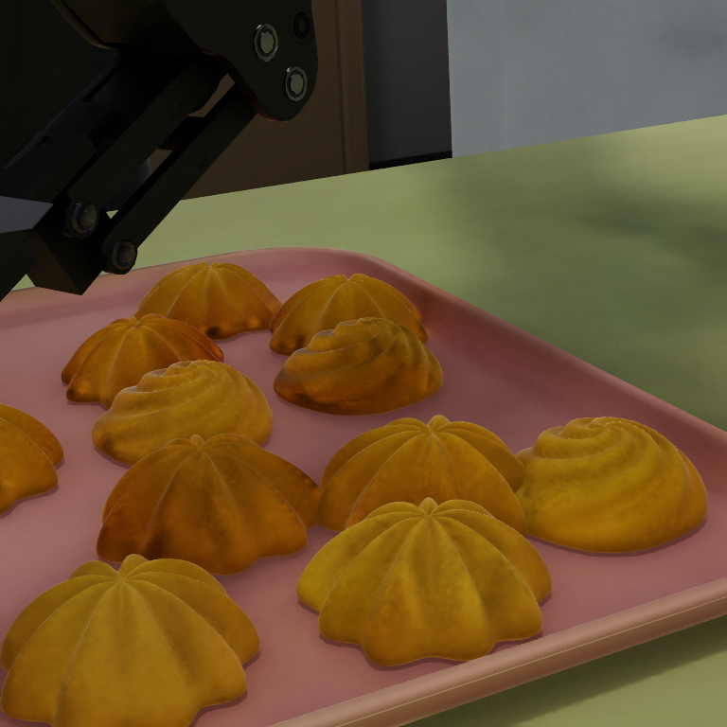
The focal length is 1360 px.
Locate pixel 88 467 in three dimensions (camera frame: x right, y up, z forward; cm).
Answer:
(-6.1, -2.3, 30.0)

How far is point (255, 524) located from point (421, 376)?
82 millimetres

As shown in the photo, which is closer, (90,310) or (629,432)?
(629,432)

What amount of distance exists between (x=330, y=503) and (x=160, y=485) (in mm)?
33

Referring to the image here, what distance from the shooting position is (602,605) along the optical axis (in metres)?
0.24

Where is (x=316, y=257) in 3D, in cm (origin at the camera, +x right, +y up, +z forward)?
(-1.5, 3.3, 42.4)

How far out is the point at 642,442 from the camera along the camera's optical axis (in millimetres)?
262

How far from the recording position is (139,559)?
0.23m

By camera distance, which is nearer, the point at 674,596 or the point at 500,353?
the point at 674,596

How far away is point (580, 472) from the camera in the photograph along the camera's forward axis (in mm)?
257

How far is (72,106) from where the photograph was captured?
216 millimetres

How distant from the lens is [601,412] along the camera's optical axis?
31.0 centimetres

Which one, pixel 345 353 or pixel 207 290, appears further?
pixel 207 290

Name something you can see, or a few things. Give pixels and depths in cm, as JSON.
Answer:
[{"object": "brown star cookie", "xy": [221, 531], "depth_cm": 25.1}, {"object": "swirl cookie", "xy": [622, 480], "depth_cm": 25.3}]

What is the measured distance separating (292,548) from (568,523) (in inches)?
2.05

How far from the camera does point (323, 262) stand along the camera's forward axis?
42.3cm

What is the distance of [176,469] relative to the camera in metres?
0.26

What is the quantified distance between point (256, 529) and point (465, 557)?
46mm
